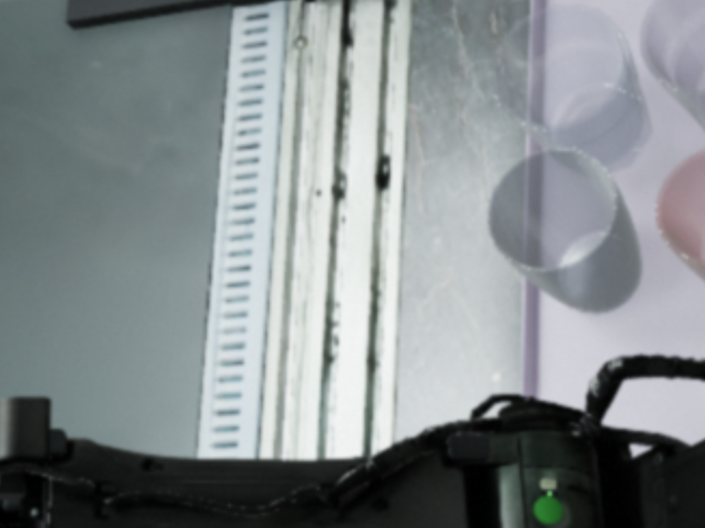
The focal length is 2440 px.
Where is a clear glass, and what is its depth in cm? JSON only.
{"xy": [593, 76], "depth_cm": 151.9}
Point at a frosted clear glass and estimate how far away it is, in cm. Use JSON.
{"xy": [572, 227], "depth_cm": 147.8}
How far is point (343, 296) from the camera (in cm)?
155.0
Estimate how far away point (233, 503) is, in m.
1.038
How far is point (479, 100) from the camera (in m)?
1.573
